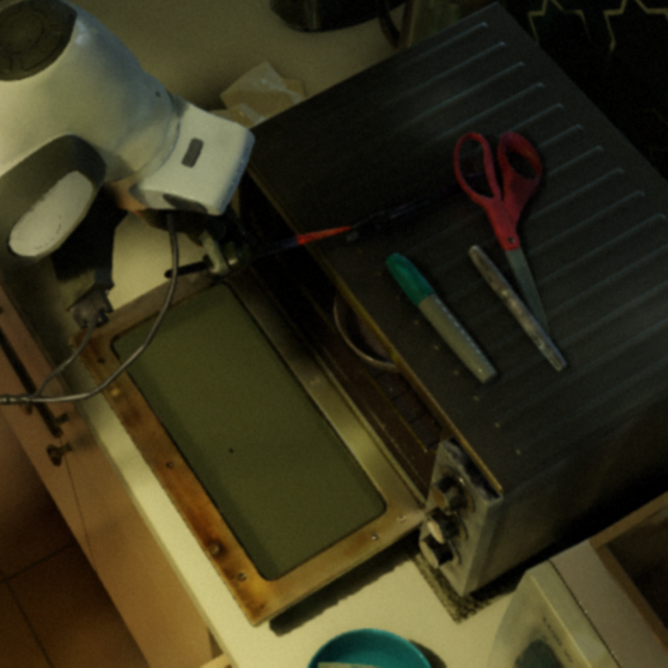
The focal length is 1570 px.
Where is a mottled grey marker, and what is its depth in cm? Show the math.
Position in the image: (532, 331)
Edges: (471, 247), (563, 369)
Span in pixels = √((563 - 471)² + (369 - 247)²) = 153 px
True span ≈ 13.3 cm
Distance = focal length · true span / span in pixels = 1570 · 13.3 / 153 = 136.5 cm
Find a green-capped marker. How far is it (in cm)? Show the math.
Position in the image: (449, 335)
Edges: (425, 298), (491, 380)
Span in pixels = √((491 - 425)² + (380 - 298)²) = 105 px
True span ≈ 8.9 cm
Distance = focal length · true span / span in pixels = 1570 · 8.9 / 105 = 133.1 cm
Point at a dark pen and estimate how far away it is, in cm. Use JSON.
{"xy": [414, 206], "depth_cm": 136.5}
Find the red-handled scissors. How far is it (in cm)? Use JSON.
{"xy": [515, 183], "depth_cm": 136.3}
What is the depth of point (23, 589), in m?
2.466
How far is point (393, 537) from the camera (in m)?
1.422
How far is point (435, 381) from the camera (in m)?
1.293
